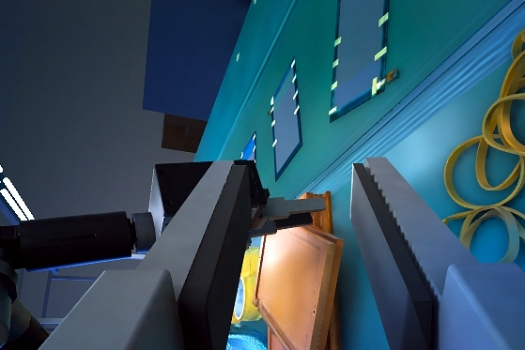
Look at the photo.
**how far forward must the claw go to be level with pixel (55, 236)**
18.9 centimetres

**What left-right and up-down translation of the end effector aligns it with pixel (55, 236), leaving depth alone?**
left by 18.4 centimetres, down by 11.8 centimetres

**How far forward is pixel (498, 72), measured from the fingertips along where the gripper points?**
27.1 centimetres

**What's the lateral misalignment of pixel (498, 72) relative to the jaws?**
right by 17.0 centimetres

